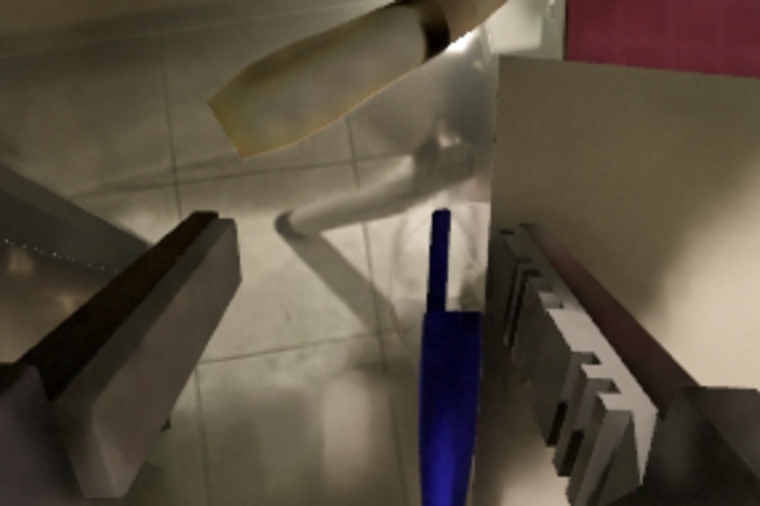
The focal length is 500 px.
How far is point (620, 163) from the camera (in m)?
0.092
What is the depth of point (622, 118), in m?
0.093
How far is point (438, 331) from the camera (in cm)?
8.2
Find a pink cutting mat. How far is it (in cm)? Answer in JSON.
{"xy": [721, 33], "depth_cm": 9.7}
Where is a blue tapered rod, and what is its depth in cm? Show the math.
Pixel: (438, 387)
Edges: (418, 386), (480, 386)
Span in pixels = 480 - 418 = 62 px
Real span ~ 1.0 cm
Depth = focal length * real span / span in pixels = 500 * 1.0 / 62 = 8.1 cm
